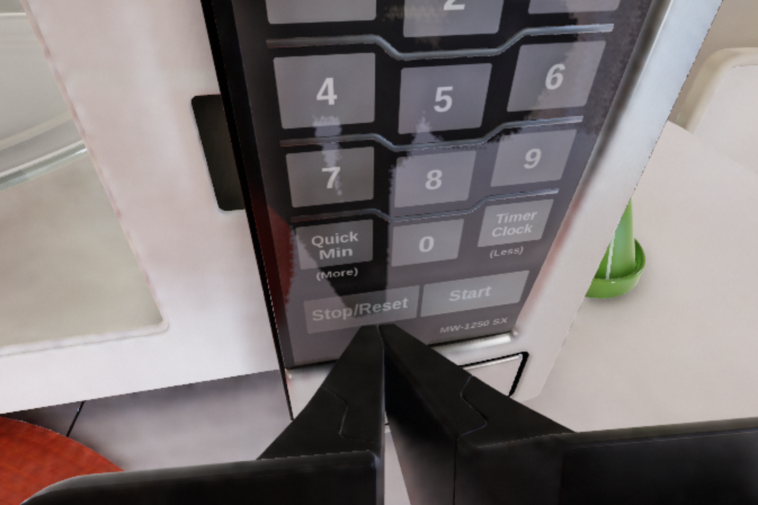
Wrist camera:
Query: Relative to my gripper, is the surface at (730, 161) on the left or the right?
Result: right
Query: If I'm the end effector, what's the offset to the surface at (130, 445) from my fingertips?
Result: left 9.1 centimetres, down 7.0 centimetres, forward 5.2 centimetres
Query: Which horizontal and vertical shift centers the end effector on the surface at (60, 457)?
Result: left 11.4 centimetres, down 6.8 centimetres
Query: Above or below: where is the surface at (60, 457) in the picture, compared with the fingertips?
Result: below
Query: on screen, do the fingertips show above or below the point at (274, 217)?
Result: below
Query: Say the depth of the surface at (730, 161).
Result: 35.6 centimetres
